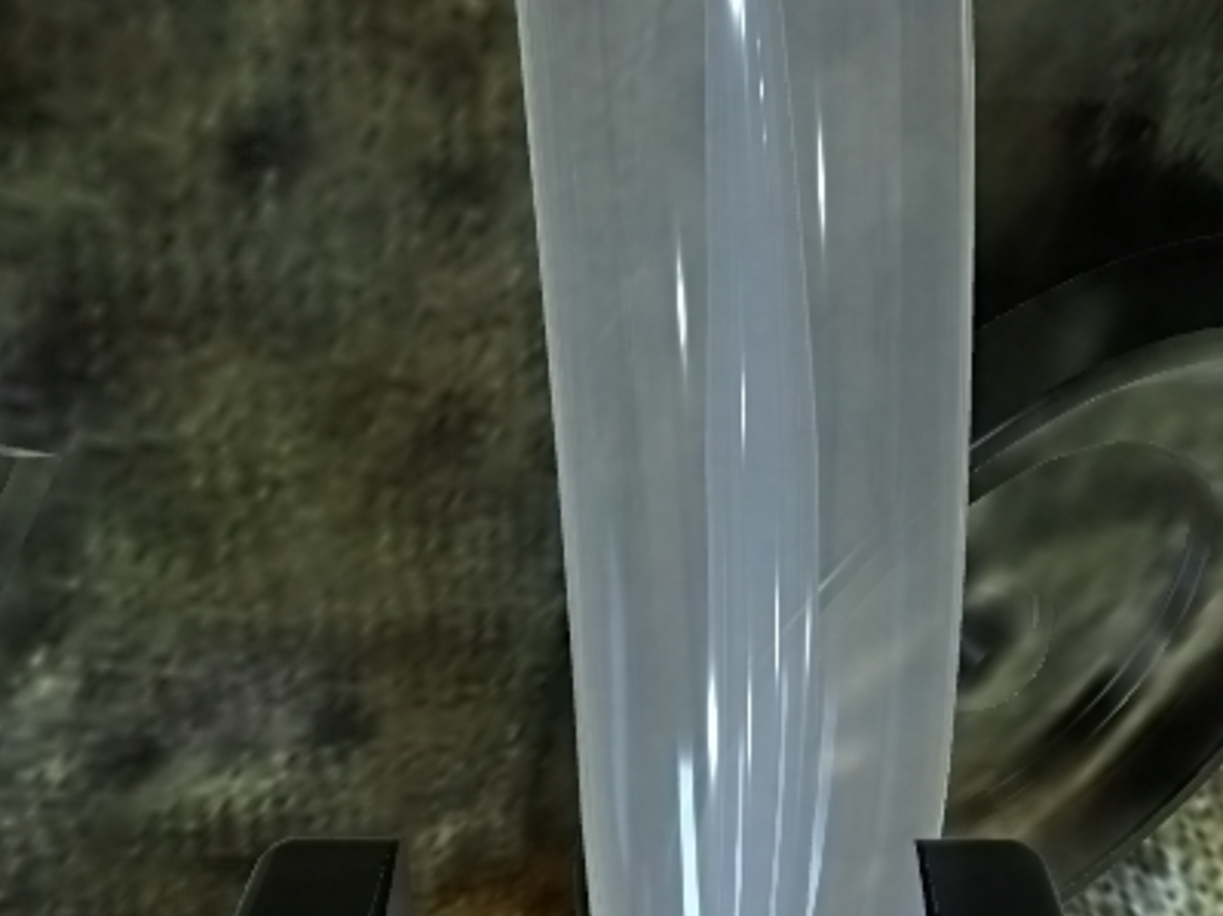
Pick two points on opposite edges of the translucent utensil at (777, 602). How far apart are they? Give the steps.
Actual size: about 2.0 cm
Edge pixels: (567, 608), (961, 598)
Size in the image = sqrt((961 - 567)^2 + (608 - 598)^2) = 394 px
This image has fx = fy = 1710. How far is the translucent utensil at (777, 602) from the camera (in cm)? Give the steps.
Depth = focal length * actual size / size in the image = 1710 * 2.0 / 394 = 8.7 cm
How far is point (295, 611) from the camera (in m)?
0.107
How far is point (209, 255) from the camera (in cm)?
8.7
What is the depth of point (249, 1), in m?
0.080
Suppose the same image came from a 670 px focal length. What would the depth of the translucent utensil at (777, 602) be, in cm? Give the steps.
Depth = focal length * actual size / size in the image = 670 * 2.0 / 394 = 3.4 cm
